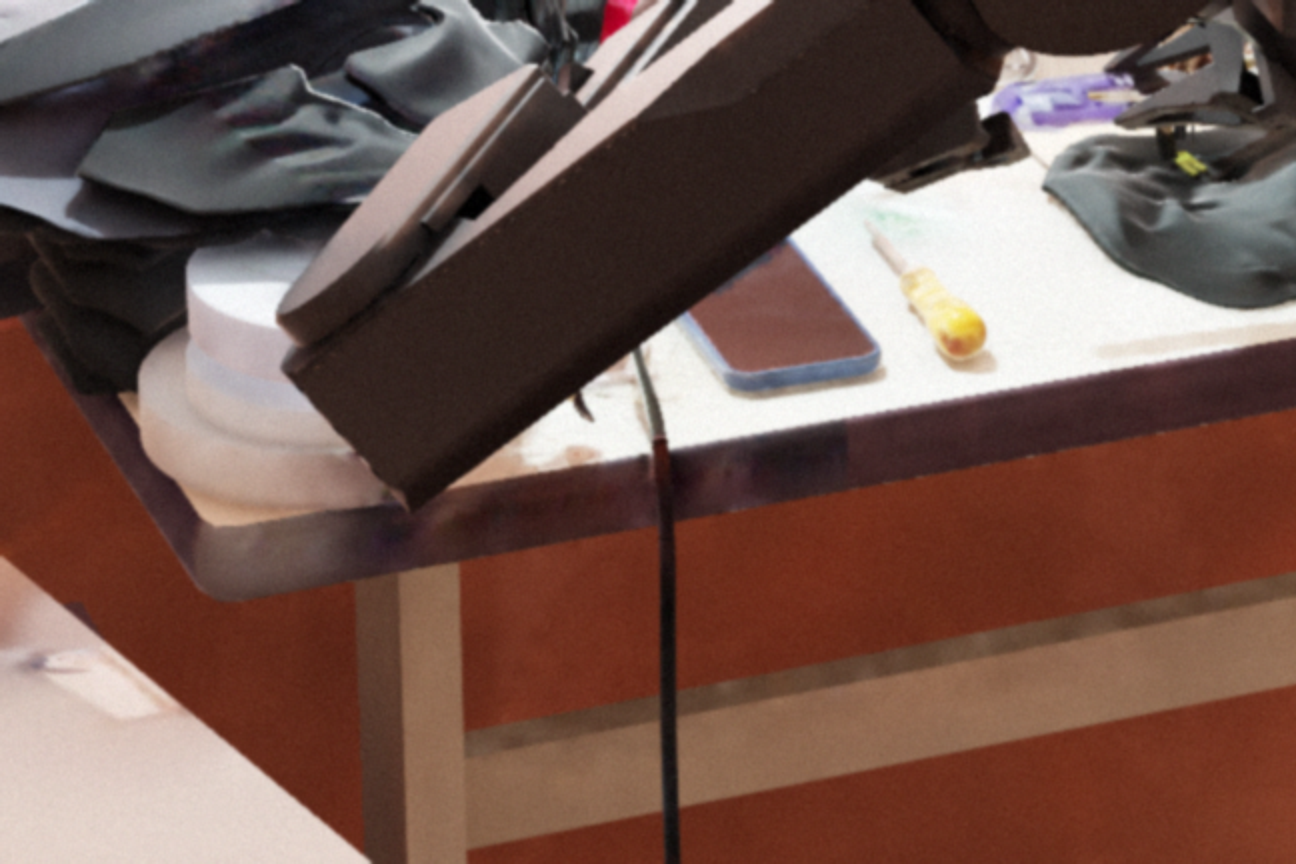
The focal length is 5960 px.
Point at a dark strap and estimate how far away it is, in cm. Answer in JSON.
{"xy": [667, 733], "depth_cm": 290.4}
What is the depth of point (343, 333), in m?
2.544
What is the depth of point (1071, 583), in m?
3.671
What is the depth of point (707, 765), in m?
3.338
